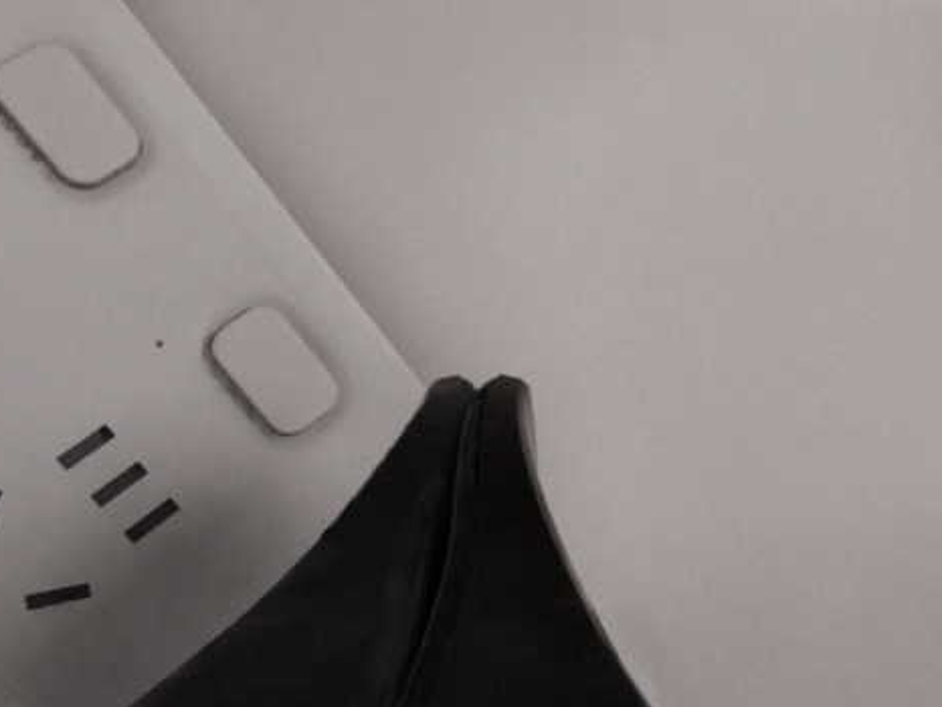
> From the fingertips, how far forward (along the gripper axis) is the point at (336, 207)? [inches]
2.7in
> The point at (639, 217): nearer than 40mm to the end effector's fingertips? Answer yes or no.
No
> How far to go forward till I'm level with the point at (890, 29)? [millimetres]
144mm
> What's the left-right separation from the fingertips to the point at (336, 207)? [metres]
Left: 0.035m
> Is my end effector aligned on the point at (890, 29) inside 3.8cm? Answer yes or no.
No
